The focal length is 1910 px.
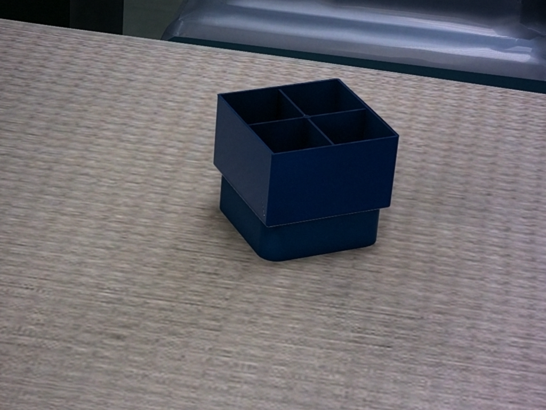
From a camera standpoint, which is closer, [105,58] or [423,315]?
[423,315]

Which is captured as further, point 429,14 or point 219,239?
point 429,14

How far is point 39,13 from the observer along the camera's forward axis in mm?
1225

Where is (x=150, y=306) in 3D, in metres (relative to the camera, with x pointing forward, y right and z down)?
(0.825, -0.053, 0.044)

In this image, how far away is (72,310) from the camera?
0.818 metres

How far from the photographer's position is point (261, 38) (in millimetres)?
1216

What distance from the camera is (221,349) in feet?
2.625

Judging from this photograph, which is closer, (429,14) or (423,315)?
(423,315)

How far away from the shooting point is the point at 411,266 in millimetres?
871

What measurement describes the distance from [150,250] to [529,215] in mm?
188

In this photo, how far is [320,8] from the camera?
1.227m

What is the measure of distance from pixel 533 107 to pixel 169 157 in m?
0.206

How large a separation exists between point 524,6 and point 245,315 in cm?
46.1

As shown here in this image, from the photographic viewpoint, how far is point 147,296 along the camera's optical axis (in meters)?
0.833

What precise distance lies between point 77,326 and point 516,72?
480 millimetres

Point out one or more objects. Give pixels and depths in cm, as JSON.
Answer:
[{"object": "dark blue box", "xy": [306, 135], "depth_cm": 87.3}]

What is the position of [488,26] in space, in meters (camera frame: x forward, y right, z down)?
(1.218, 0.137, -0.113)

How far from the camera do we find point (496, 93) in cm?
103.1
